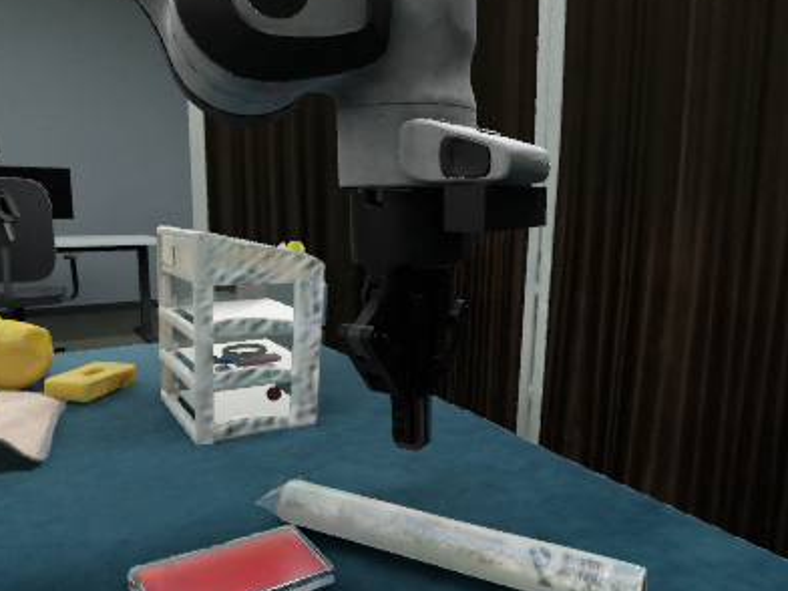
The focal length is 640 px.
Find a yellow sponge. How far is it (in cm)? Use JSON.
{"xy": [95, 384], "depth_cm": 88.3}
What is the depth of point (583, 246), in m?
1.050
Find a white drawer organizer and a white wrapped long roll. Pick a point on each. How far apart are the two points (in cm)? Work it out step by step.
White drawer organizer: at (258, 340), depth: about 77.5 cm
White wrapped long roll: at (294, 503), depth: about 54.1 cm
Offset across the image: about 15.6 cm
Depth offset = 77.5 - 54.1 = 23.4 cm
Total distance = sqrt(offset across the image^2 + depth offset^2) = sqrt(15.6^2 + 23.4^2) = 28.1 cm
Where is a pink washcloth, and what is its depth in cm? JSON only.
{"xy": [33, 429], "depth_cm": 76.0}
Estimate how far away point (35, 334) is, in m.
0.944
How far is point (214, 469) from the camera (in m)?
0.673
